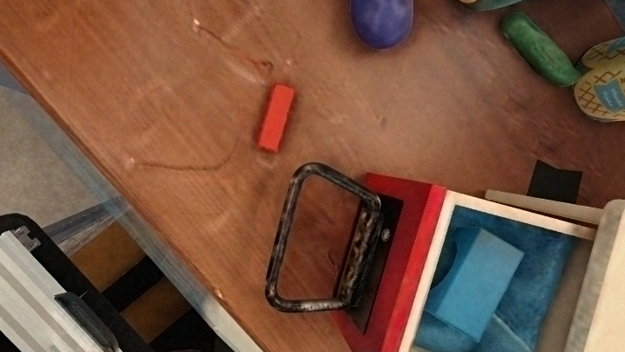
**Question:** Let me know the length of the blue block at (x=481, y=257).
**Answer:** 60mm

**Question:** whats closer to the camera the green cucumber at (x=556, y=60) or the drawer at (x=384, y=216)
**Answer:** the drawer

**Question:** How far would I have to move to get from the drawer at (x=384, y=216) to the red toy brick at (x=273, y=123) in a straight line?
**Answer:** 98mm

